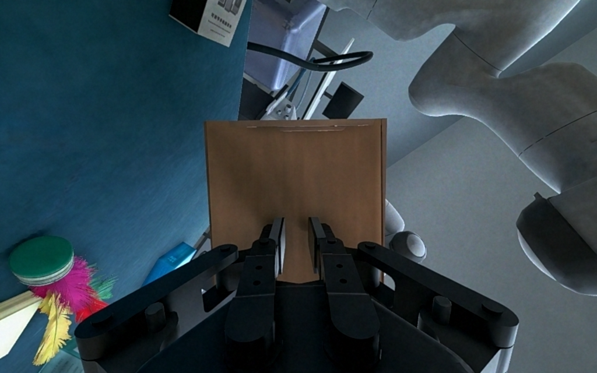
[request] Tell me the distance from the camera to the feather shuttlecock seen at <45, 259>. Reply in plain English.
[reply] 19.8 centimeters.
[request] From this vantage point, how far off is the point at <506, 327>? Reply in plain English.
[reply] 6.1 centimeters, roughly.
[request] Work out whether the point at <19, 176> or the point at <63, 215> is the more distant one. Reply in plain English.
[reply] It would be the point at <63, 215>.
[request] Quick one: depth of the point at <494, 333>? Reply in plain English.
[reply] About 6.2 centimeters.
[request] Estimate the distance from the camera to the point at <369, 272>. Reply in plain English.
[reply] Roughly 10.3 centimeters.
